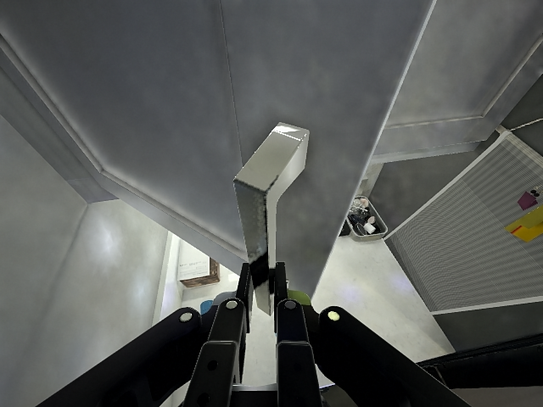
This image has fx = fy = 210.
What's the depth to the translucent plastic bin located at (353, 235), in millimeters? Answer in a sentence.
Along the camera's viewing axis, the translucent plastic bin located at (353, 235) is 868 millimetres out.

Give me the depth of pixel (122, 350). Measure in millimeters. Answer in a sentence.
Seen from the camera, pixel (122, 350) lies at a depth of 73 millimetres.

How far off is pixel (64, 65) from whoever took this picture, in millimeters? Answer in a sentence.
The z-distance from the camera to pixel (64, 65) is 159 millimetres.

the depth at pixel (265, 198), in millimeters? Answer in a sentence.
Seen from the camera, pixel (265, 198) lies at a depth of 64 millimetres.

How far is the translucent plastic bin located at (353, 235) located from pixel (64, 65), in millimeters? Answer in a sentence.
The estimated distance from pixel (64, 65) to the translucent plastic bin located at (353, 235) is 902 millimetres.

